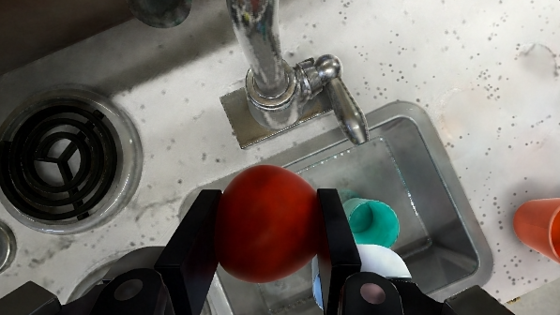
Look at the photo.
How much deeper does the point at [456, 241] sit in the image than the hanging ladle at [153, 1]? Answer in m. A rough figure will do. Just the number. 0.08
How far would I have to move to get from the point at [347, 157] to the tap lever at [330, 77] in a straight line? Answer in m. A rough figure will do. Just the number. 0.13
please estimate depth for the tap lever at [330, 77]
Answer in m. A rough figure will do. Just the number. 0.20
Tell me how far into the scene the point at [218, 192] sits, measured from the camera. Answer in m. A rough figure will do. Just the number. 0.09
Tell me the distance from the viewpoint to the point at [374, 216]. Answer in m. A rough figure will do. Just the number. 0.30
